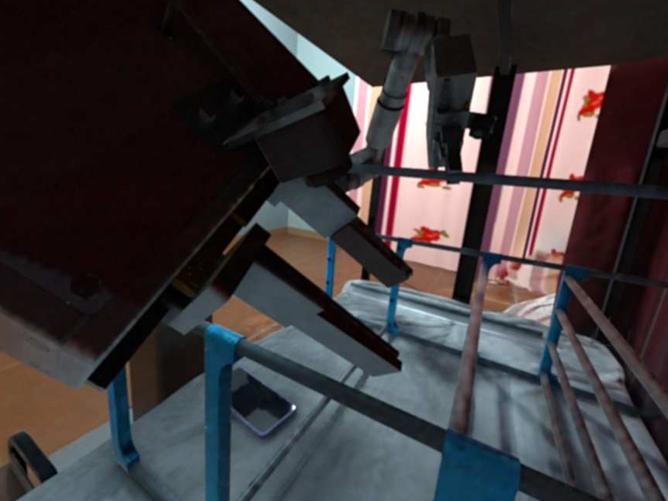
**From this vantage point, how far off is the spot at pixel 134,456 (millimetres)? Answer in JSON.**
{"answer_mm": 385}

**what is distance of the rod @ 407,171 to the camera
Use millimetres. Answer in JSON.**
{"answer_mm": 385}

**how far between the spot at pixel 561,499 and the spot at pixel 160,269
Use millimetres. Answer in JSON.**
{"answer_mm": 204}

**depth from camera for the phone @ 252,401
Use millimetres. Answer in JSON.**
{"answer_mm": 516}

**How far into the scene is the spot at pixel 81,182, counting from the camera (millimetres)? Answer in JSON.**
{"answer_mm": 59}

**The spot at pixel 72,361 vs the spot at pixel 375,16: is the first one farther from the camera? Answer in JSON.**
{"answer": false}

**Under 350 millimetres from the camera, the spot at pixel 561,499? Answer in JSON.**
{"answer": true}

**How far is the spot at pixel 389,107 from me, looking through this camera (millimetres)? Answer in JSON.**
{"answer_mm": 614}

